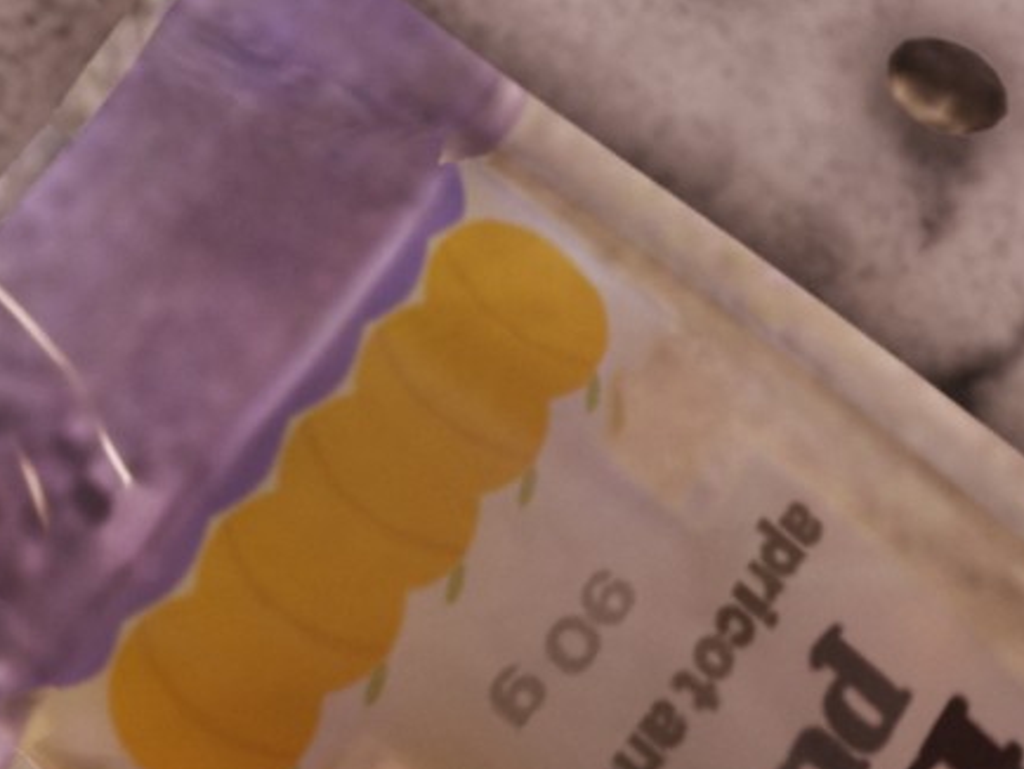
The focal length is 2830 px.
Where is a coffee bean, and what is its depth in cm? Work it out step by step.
Pixel: (916, 69)
Endpoints: (902, 42), (989, 129)
Apparent span = √((989 - 902)² + (129 - 42)²) = 123 px
Real span ≈ 1.1 cm
Depth = focal length × real span / apparent span = 2830 × 1.1 / 123 = 25.3 cm
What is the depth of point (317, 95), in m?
0.232
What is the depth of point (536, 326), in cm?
22.2
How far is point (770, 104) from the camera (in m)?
0.254
